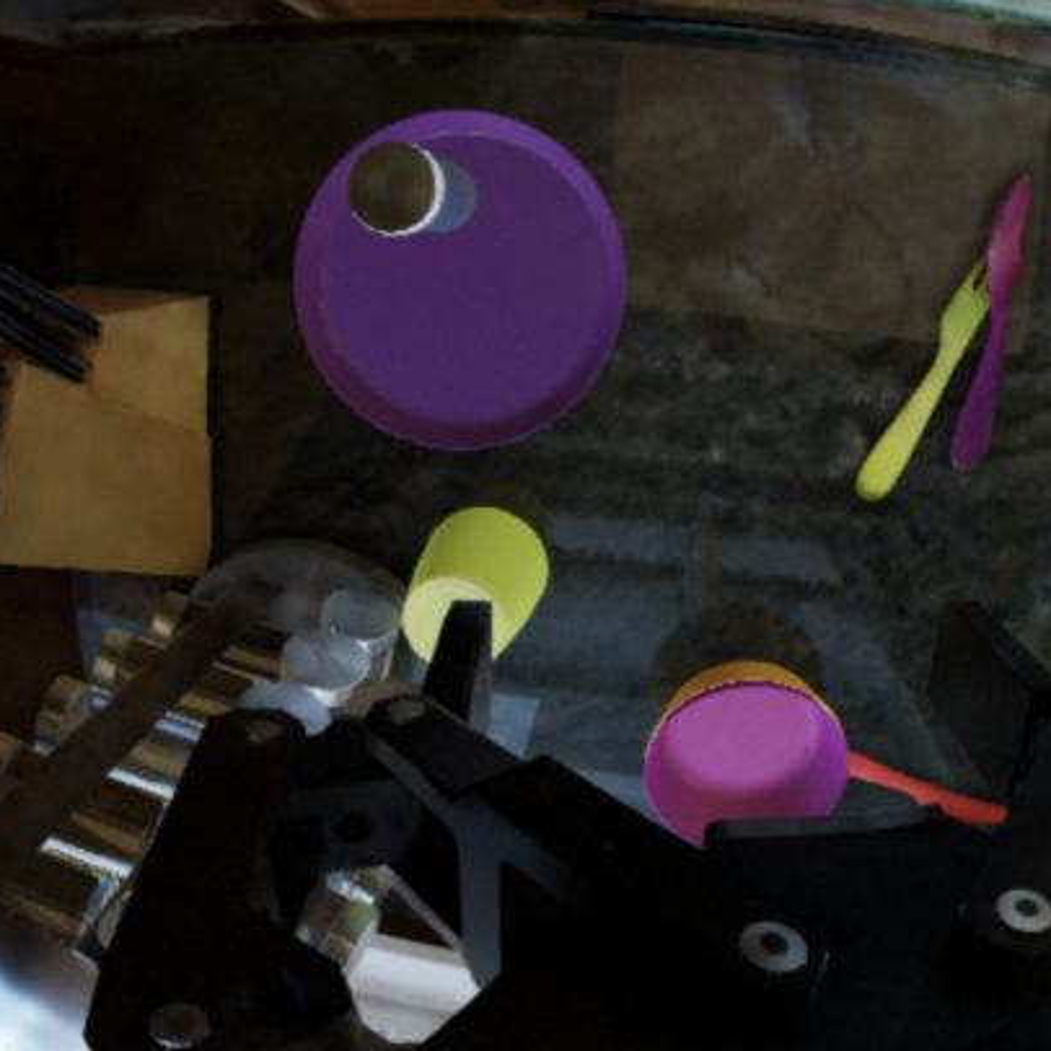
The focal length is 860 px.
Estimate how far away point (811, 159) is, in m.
0.437
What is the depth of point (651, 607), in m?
0.506
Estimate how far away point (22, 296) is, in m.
0.321
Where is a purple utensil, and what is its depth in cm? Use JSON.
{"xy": [1005, 278], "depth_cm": 42.7}
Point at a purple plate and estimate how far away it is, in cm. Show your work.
Pixel: (464, 342)
Endpoints: (342, 160), (579, 398)
Apparent span = √((579 − 342)² + (398 − 160)²) = 336 px
True span ≈ 18.8 cm
Depth = focal length × true span ÷ apparent span = 860 × 18.8 ÷ 336 = 48.1 cm
